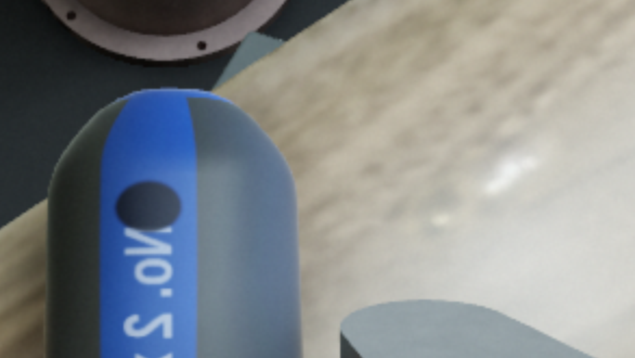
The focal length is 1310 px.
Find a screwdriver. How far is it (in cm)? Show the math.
Location: (157, 320)
Endpoints: (43, 342), (303, 342)
Size in the image = 303 - 43 = 260 px
Real size ≈ 3.0 cm
Distance = focal length * real size / size in the image = 1310 * 3.0 / 260 = 15.1 cm
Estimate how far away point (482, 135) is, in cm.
18.7
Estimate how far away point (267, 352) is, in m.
0.149
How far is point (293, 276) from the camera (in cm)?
15.5
